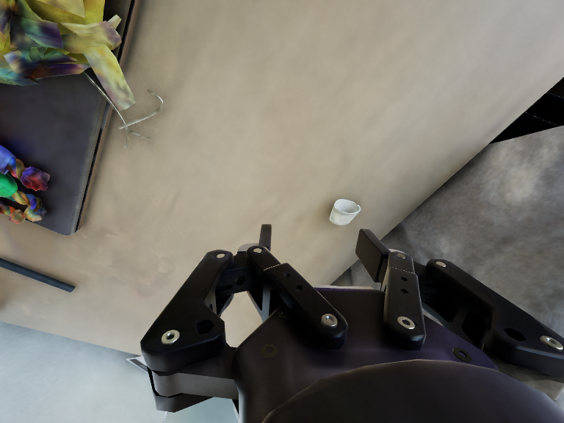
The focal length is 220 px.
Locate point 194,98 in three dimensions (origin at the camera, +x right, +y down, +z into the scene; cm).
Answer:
(-7.2, -9.4, 18.1)

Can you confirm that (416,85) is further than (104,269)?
No

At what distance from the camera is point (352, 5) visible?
0.484 feet

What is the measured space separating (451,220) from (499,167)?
57 mm

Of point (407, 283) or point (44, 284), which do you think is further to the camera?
point (44, 284)

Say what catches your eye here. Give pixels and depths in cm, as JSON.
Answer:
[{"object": "pen", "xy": [42, 277], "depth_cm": 30.2}, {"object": "small cap", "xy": [338, 213], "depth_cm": 21.2}]

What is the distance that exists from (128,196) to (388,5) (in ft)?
0.920

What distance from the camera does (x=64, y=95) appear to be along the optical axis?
0.165 meters

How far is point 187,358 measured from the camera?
65 millimetres

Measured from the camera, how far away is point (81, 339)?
1.350ft

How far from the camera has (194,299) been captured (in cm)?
8.1

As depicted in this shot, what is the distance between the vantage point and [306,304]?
0.251 feet

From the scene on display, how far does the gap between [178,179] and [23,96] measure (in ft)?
0.396

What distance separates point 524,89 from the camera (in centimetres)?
17.3

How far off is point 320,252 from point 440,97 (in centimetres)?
19.2

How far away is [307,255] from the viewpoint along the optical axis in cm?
27.8

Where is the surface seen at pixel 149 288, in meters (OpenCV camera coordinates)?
(-0.196, 0.113, 0.322)

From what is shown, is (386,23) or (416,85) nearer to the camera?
(386,23)
